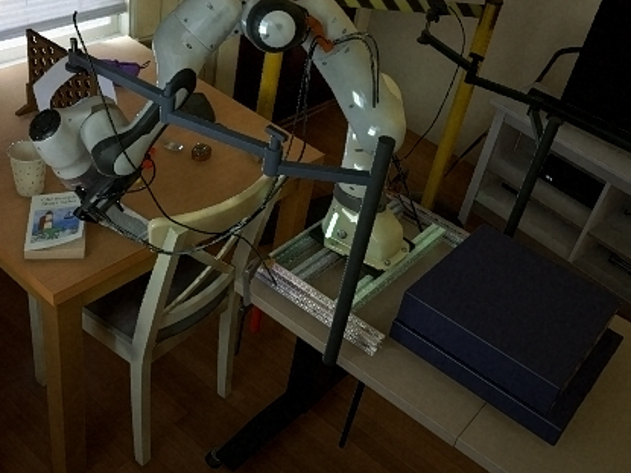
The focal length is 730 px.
is the camera less than 0.7 m away from the paperback book at (41, 234)
True or false? False
I need to know which is nearer the camera, the spot at pixel (456, 408) or the spot at pixel (186, 443). spot at pixel (456, 408)
Tell me the distance from the viewpoint to the spot at pixel (9, 113). I need it in meters. Just the number. 2.00
4 m: is the spot at pixel (514, 92) farther than that from the camera? True or false? False
For this image, is the spot at pixel (399, 262) less than 3 m away from the camera? True or false? True
